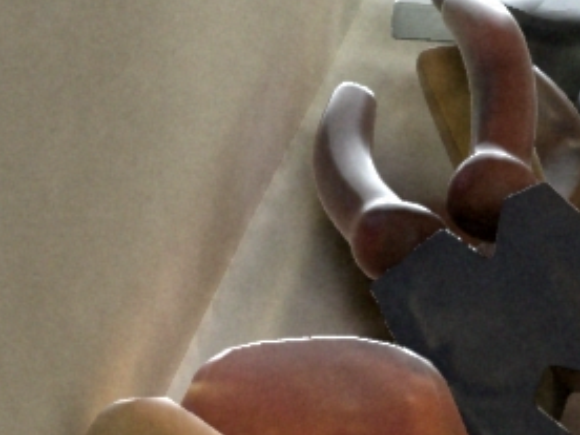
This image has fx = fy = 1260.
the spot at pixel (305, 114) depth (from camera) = 37.0 centimeters
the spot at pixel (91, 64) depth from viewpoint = 18.0 centimeters
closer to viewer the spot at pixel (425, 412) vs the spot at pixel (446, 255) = the spot at pixel (425, 412)
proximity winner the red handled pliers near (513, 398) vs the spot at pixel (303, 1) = the red handled pliers near (513, 398)
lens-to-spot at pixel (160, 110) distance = 22.1 centimeters
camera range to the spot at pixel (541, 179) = 28.9 centimeters
